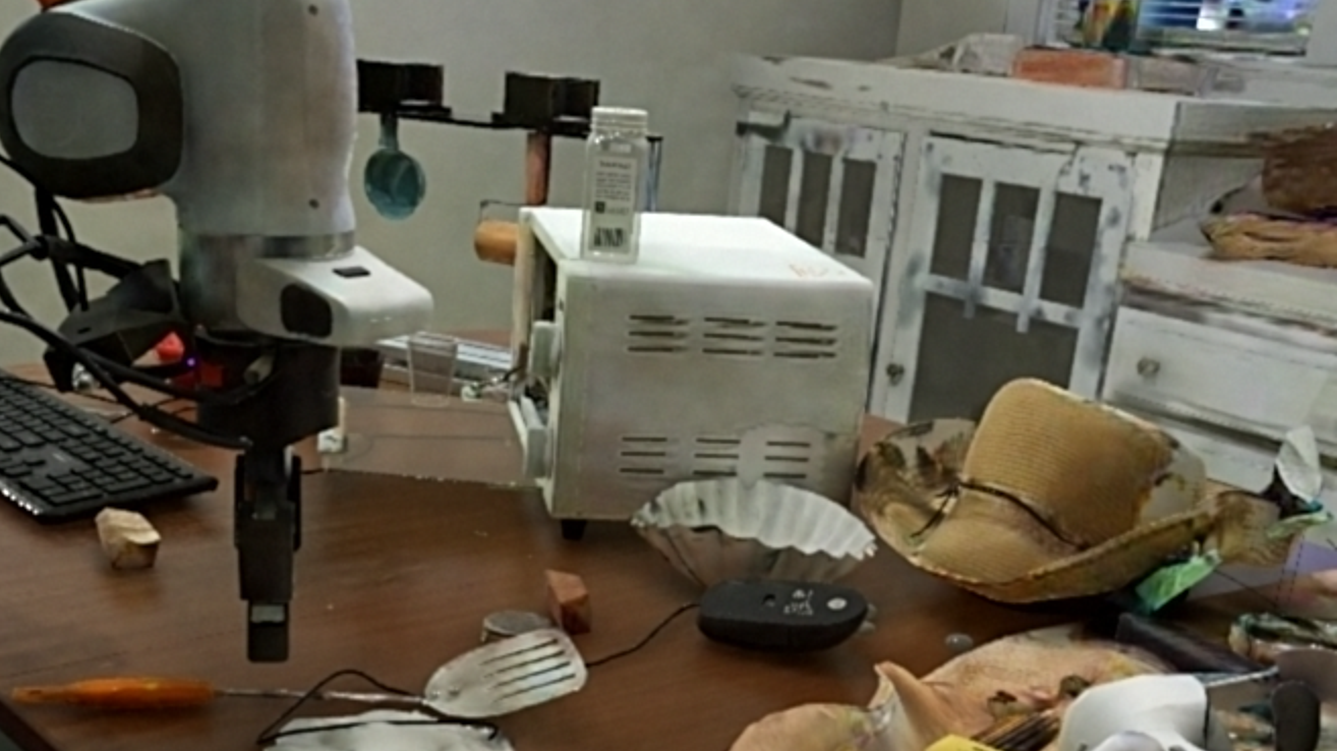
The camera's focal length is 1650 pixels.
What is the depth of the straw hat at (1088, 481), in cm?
112.0
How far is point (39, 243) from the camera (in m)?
0.76
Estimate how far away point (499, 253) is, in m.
1.61
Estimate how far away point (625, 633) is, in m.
1.05
